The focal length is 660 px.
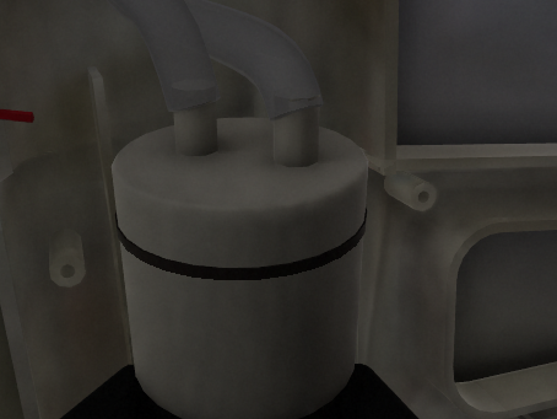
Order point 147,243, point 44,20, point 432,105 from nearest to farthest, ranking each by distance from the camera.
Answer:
point 147,243
point 44,20
point 432,105

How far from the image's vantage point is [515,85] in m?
0.134

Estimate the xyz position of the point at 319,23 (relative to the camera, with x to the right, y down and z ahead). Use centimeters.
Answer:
(0.7, -3.2, 11.5)

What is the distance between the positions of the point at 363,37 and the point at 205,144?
5.0 centimetres

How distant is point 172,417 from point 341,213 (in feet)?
0.101

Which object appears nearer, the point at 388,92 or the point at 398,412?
the point at 398,412

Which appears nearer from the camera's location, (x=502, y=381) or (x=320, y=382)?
(x=320, y=382)

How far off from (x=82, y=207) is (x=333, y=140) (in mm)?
56

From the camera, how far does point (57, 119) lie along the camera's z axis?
0.103 m

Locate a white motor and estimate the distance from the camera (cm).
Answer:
(279, 226), 5.9 cm

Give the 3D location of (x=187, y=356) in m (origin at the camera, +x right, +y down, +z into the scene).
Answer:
(-0.009, 0.015, 0.066)

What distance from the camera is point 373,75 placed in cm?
10.6

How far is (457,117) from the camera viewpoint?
13.3cm

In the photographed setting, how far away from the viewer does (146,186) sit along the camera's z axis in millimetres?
62

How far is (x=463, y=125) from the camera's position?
5.29 inches

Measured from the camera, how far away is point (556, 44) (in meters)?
0.134

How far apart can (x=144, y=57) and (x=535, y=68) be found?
0.079 meters

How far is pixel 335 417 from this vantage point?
0.078m
